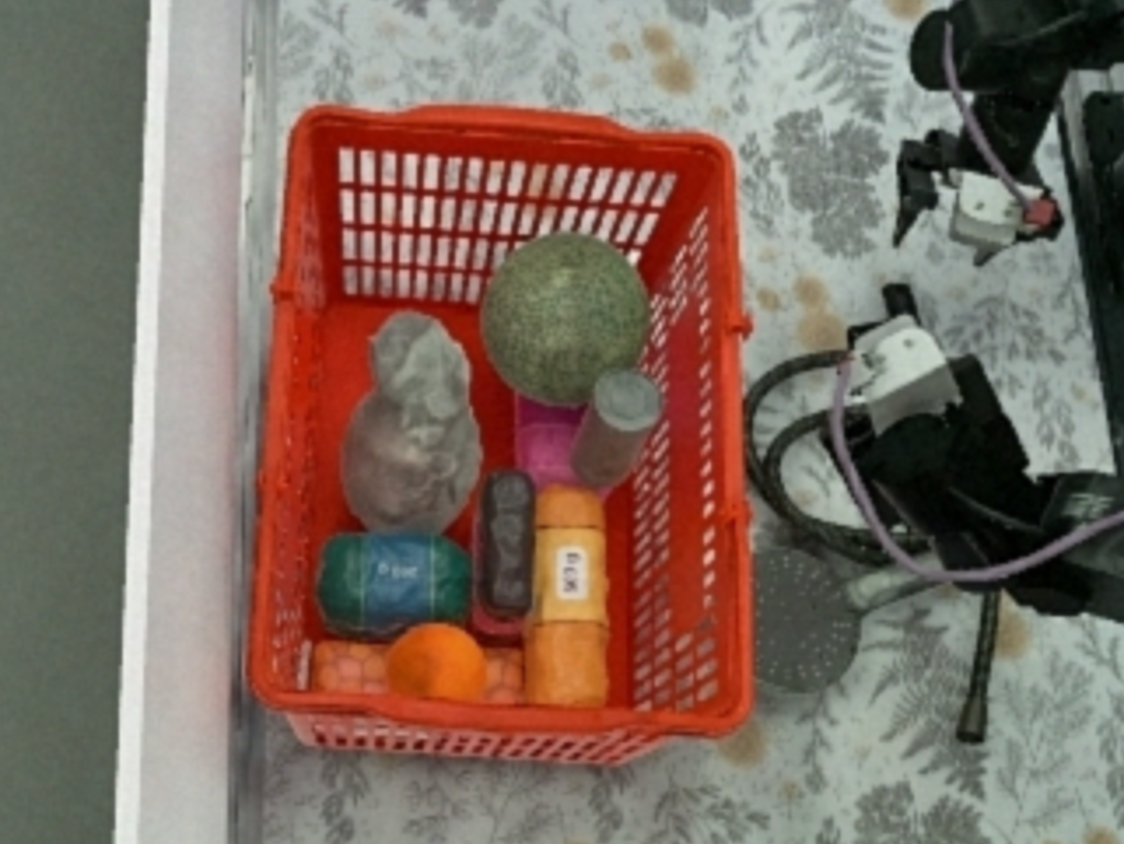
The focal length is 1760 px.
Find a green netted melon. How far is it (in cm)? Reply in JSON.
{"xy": [569, 323], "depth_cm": 127.4}
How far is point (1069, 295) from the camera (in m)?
1.530
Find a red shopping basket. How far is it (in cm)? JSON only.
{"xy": [495, 134], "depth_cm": 127.6}
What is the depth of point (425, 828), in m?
1.326
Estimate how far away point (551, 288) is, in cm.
127.7
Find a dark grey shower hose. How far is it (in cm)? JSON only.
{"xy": [772, 474], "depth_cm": 141.9}
